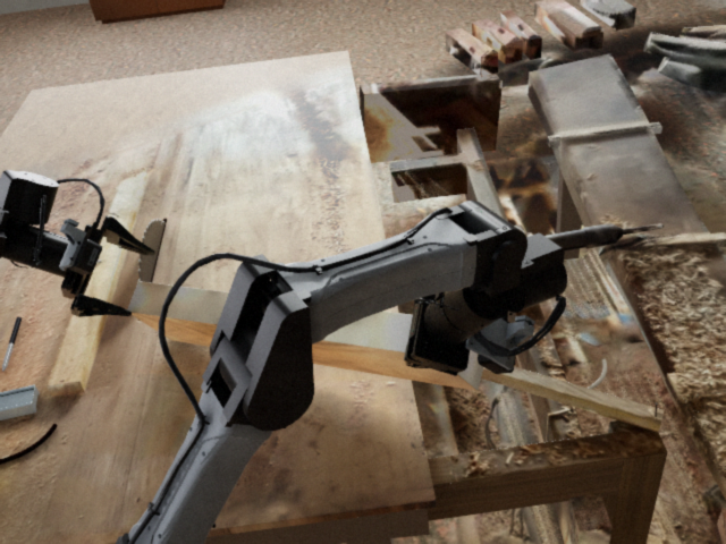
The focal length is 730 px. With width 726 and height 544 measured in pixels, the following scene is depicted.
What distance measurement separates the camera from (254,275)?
0.619m

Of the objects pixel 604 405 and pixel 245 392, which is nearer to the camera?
pixel 245 392

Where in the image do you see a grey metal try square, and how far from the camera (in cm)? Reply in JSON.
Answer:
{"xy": [11, 399], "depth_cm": 110.6}

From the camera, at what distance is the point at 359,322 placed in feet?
3.030

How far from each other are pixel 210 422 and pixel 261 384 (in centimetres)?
8.2

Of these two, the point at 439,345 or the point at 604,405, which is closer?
the point at 439,345

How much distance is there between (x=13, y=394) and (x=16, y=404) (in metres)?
0.023

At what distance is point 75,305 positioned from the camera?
1.021m

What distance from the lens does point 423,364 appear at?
82.6 centimetres

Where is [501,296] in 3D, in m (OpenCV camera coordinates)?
(0.142, 0.025, 0.739)

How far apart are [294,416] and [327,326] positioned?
0.283ft

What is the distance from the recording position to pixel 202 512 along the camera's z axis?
0.673 metres

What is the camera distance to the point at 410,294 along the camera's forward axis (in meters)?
0.665

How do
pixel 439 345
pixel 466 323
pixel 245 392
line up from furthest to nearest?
pixel 439 345 → pixel 466 323 → pixel 245 392

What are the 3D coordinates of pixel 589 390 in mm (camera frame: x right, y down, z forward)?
(325, 170, 1042)

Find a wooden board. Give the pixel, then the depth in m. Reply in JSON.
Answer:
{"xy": [577, 394], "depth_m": 1.036}

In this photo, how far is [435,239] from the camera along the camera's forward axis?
2.190 feet

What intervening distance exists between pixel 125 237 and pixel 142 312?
0.376ft

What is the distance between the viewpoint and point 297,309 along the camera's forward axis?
0.577m
